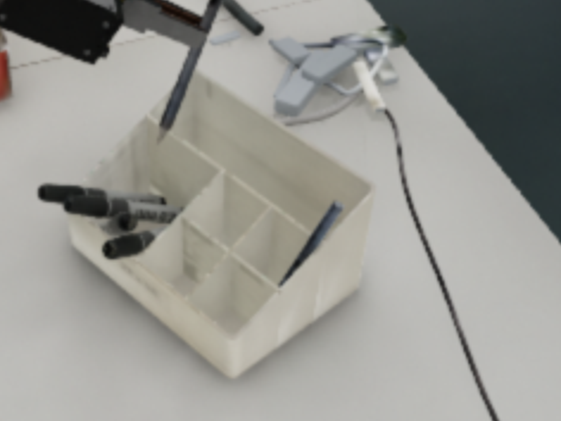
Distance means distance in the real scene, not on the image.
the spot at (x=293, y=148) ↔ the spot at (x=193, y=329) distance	18.2 centimeters
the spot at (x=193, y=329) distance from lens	98.3 centimeters
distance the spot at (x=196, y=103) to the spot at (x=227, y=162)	6.4 centimeters
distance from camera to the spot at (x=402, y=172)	116.8 centimeters
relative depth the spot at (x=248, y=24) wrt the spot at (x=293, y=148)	28.7 centimeters
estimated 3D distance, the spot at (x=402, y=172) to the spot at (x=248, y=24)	27.5 centimeters
